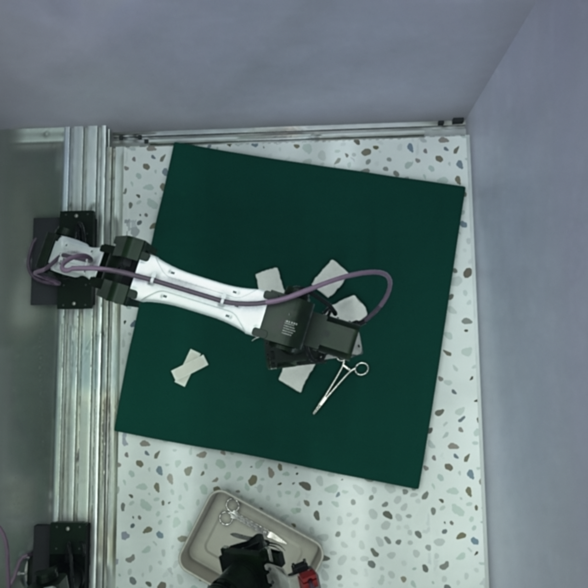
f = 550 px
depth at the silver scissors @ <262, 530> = 1054 millimetres.
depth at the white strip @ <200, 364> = 1093 millimetres.
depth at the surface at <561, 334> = 695 millimetres.
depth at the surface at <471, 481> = 1046 millimetres.
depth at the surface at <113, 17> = 784 millimetres.
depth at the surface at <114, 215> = 1145 millimetres.
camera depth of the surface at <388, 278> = 819 millimetres.
